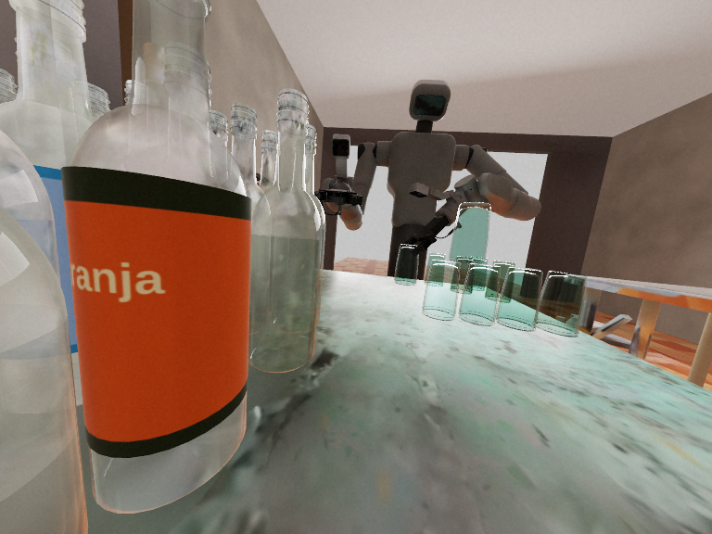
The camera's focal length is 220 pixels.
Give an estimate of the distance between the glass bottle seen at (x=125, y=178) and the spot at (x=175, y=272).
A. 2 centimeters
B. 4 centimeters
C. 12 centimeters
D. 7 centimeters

B.

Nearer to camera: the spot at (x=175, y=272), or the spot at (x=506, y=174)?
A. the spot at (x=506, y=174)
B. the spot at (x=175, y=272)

B.

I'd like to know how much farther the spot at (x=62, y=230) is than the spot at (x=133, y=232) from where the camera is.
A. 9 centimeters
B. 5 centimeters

B.

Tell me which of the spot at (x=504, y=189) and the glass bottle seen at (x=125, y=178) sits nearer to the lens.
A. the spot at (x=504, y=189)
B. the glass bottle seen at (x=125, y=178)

B.

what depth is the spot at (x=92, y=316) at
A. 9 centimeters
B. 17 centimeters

A.

